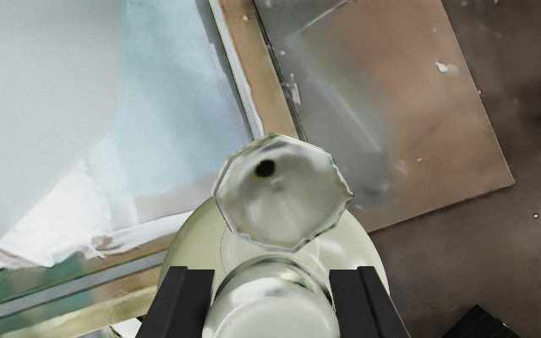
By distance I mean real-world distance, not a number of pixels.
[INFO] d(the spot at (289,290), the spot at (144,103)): 0.382 m.
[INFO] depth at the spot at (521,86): 0.420 m.
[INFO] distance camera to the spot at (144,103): 0.409 m.
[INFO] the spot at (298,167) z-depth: 0.087 m.
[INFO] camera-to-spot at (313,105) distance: 0.413 m.
